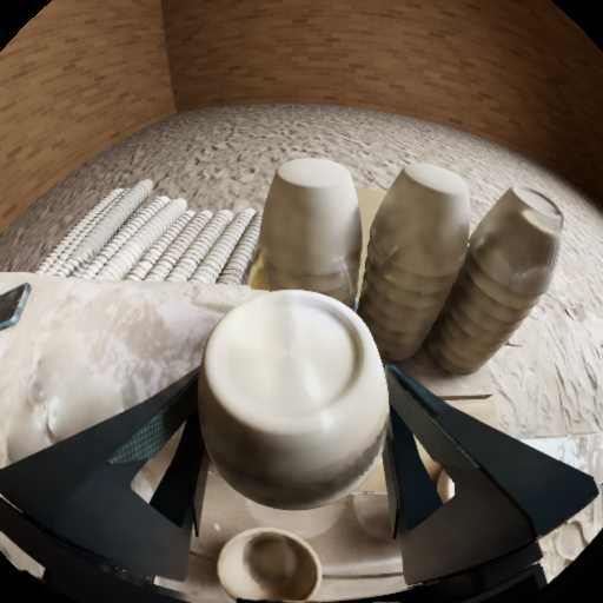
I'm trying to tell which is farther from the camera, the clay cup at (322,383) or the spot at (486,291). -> The spot at (486,291) is the more distant one.
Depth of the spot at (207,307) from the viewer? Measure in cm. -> Somewhere near 24.9cm.
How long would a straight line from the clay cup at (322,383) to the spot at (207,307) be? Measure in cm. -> The distance is about 21.6cm.
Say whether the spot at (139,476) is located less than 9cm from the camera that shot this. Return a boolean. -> False
